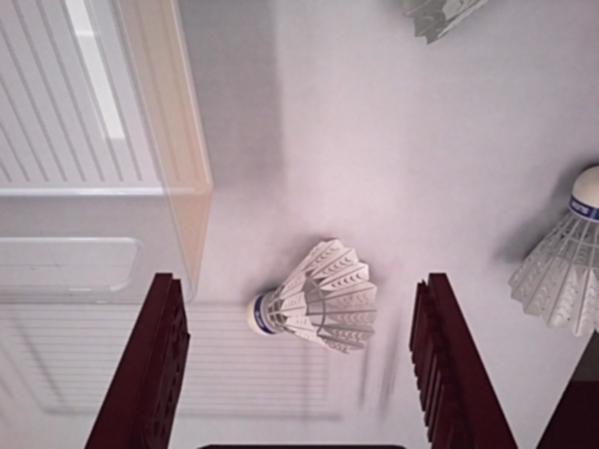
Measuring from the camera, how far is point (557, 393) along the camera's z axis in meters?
0.459

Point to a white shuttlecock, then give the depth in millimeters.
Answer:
(589, 184), 296 millimeters

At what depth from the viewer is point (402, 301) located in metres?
0.391

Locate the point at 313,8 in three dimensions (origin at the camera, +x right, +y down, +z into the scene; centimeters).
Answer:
(0.6, -9.0, 25.7)

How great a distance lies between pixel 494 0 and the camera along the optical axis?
9.88 inches

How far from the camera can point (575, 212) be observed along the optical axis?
304mm

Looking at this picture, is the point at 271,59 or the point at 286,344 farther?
the point at 286,344

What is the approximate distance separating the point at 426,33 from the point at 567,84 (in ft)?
0.286

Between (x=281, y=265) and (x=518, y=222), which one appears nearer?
(x=518, y=222)

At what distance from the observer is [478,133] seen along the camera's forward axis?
298 mm

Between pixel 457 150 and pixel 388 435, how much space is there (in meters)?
0.300

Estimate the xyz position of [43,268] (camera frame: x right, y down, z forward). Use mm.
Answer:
(-159, 27, 384)

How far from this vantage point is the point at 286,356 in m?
0.441

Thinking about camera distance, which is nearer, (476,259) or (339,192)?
(339,192)

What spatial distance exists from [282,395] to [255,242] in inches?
6.77

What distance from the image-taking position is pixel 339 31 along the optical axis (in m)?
0.264

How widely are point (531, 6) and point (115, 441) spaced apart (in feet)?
0.758

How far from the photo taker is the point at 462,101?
28.5cm
